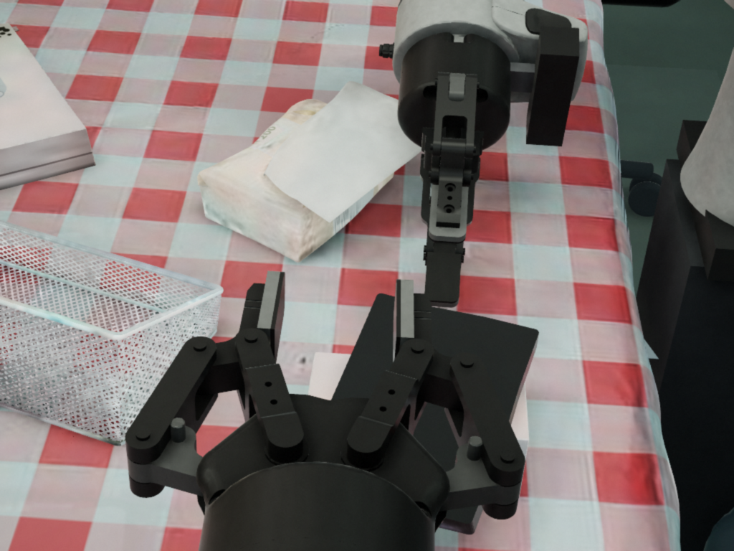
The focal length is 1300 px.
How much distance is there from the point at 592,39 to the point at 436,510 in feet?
2.757

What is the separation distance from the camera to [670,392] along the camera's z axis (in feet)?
3.301

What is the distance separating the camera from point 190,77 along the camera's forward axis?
1.104 metres

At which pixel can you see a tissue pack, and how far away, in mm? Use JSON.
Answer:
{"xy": [342, 133], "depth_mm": 938}

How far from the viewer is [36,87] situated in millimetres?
1015

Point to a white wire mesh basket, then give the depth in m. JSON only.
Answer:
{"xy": [44, 313], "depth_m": 0.719}

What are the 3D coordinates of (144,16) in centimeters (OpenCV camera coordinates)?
(-20.4, -23.6, 118.6)

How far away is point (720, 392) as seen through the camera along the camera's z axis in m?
1.003

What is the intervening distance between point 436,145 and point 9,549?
0.331 metres

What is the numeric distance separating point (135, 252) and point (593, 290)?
0.321m

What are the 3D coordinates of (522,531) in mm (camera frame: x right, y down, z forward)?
(87, 143, 726)

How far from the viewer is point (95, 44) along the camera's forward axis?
3.746 ft

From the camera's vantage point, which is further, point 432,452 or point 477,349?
point 477,349

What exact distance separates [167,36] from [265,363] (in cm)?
75.0

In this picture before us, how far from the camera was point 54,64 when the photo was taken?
111.1cm

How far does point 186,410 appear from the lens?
0.454m

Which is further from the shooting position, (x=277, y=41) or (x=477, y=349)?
(x=277, y=41)

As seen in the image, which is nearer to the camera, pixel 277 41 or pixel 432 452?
pixel 432 452

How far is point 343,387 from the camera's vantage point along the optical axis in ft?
2.385
